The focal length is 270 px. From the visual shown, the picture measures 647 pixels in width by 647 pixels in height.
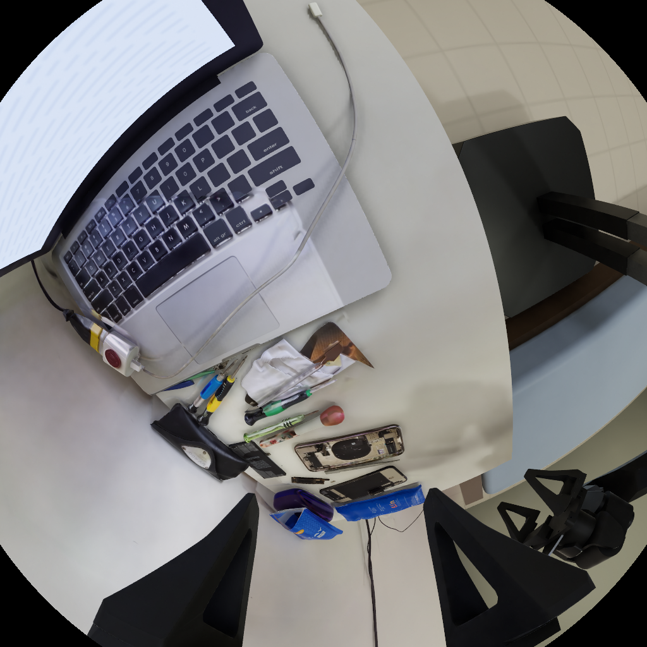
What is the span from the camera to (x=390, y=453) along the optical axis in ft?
1.17

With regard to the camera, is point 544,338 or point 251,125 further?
point 544,338

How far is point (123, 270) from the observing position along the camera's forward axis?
0.21m

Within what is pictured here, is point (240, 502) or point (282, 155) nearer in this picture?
point (240, 502)

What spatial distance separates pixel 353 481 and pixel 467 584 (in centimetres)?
38.1

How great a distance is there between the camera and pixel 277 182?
18.3cm

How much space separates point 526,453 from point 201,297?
1325mm

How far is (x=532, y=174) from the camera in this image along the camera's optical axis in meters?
0.56

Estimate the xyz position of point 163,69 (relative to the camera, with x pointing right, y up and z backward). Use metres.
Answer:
(-0.104, 0.166, -0.097)

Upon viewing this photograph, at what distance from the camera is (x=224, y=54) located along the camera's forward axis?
116mm

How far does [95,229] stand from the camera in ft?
0.63

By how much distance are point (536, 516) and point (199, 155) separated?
0.61m

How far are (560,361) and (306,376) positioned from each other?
33.65 inches

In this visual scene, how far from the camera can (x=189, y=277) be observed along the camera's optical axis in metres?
0.22

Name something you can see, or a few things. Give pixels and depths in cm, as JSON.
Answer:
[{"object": "white adapter", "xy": [120, 345], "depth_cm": 23.1}, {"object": "black phone battery", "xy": [260, 464], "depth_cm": 37.3}, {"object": "black glasses case", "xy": [217, 458], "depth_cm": 33.8}, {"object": "white charging cable", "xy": [135, 366], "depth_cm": 24.5}, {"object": "black cable connector", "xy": [85, 328], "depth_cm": 22.0}, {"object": "blue screen package", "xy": [412, 496], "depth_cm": 41.8}]

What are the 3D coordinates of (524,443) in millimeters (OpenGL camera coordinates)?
(823, -490, -813)

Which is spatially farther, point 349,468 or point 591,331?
point 591,331

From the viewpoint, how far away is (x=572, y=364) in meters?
0.62
